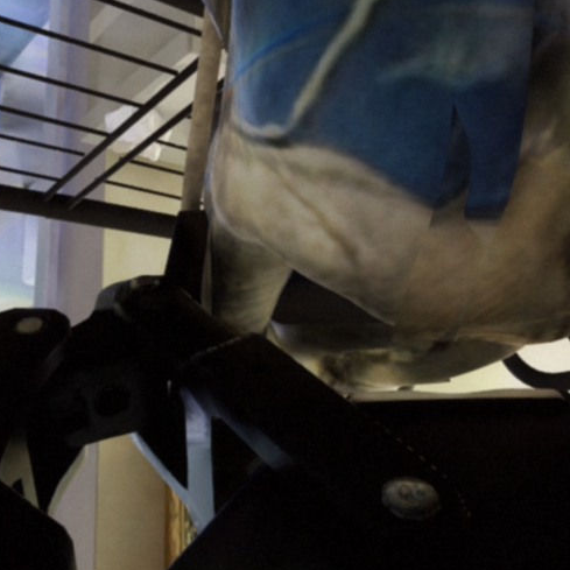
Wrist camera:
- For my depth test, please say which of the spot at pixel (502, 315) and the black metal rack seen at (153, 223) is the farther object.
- the black metal rack seen at (153, 223)
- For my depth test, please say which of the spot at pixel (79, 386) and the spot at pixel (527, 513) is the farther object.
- the spot at pixel (79, 386)
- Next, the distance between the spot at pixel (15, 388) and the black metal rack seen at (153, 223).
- I'd say 350 millimeters.
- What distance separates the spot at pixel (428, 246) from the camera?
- I'd estimate 84 millimeters.
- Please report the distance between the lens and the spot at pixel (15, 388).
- Close to 99 millimeters.
